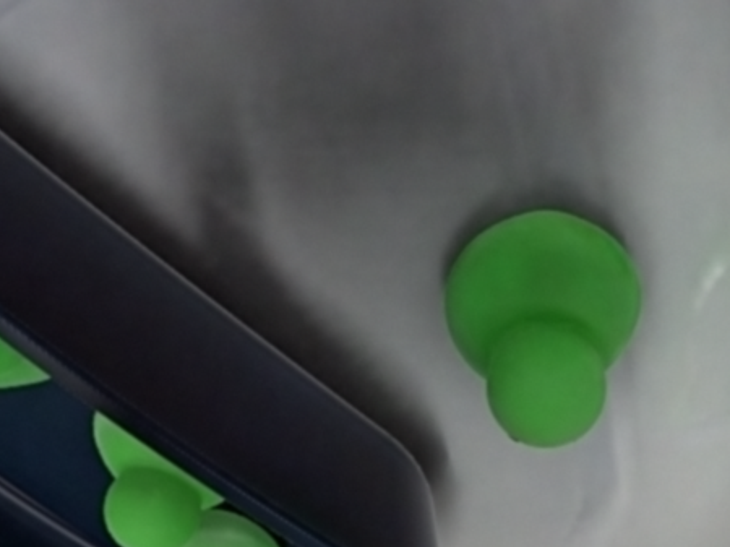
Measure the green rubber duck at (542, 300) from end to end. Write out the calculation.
Real size ≈ 4.9 cm
Endpoints: (495, 420), (575, 217)
Size in pixels = sqrt((575 - 495)^2 + (420 - 217)^2) = 218 px
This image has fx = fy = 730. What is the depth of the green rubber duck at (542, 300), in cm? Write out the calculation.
Distance = focal length * real size / size in pixels = 730 * 4.9 / 218 = 16.4 cm
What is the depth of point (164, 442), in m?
0.13
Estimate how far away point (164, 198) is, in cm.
17.6
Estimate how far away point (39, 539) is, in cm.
24.9
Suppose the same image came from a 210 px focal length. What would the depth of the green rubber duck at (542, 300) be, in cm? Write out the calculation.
Distance = focal length * real size / size in pixels = 210 * 4.9 / 218 = 4.7 cm
